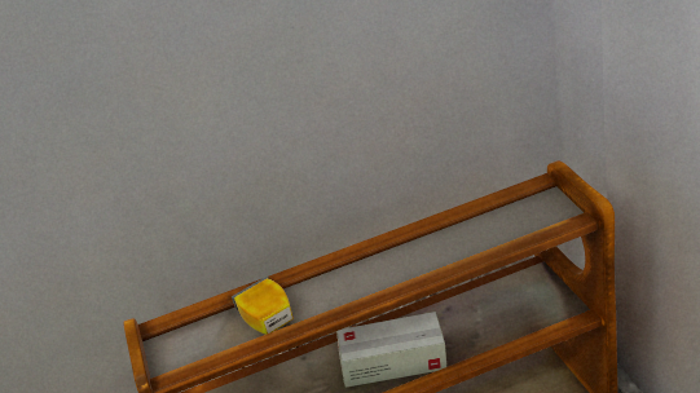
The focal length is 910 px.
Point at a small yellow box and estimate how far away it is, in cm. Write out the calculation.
Location: (255, 303)
Edge pixels: (243, 319), (285, 294)
Span in the image = sqrt((285 - 243)^2 + (319 - 294)^2) = 49 px
True span: about 4.8 cm
Distance from the camera = focal length * true span / span in the image = 910 * 4.8 / 49 = 89.1 cm
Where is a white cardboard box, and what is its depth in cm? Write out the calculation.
Location: (406, 348)
Edge pixels: (340, 358), (443, 340)
Span in the image = sqrt((443 - 340)^2 + (358 - 340)^2) = 105 px
True span: about 11.2 cm
Distance from the camera = focal length * true span / span in the image = 910 * 11.2 / 105 = 97.1 cm
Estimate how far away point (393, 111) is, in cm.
101.8
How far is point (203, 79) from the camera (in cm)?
92.5
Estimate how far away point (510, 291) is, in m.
1.054
